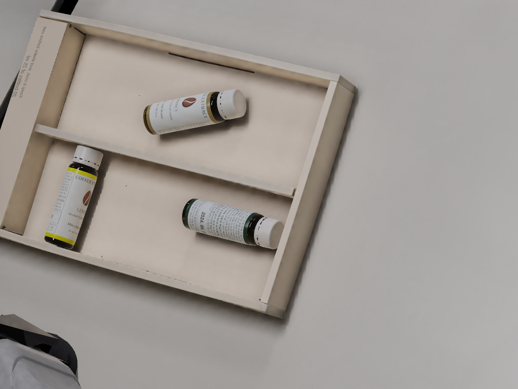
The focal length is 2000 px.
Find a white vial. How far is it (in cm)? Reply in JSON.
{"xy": [65, 227], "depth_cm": 153.5}
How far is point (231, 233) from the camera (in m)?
1.460
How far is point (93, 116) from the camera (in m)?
1.576
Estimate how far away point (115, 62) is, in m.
1.579
